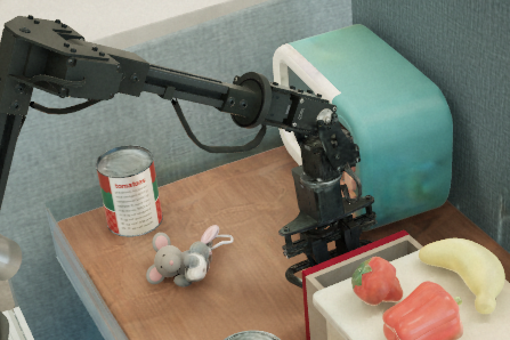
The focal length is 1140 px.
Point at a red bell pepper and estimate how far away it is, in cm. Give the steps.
Location: (418, 312)
Endpoints: (383, 330), (461, 303)
Span in pixels = sqrt((461 - 383)^2 + (330 - 303)^2) = 83 px
Actual span: about 6.7 cm
Depth = focal length * actual span / span in pixels = 1140 * 6.7 / 83 = 92.0 cm
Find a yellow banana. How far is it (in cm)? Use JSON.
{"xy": [475, 267], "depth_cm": 95.1}
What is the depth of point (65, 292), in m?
1.371
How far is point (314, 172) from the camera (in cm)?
105.8
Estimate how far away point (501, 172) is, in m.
1.140
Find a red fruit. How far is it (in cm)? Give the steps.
Location: (372, 280)
Endpoints: (353, 289), (395, 275)
Span in pixels = sqrt((395 - 353)^2 + (289 - 275)^2) = 44 px
Actual span: about 3.7 cm
Depth = focal length * actual span / span in pixels = 1140 * 3.7 / 44 = 95.9 cm
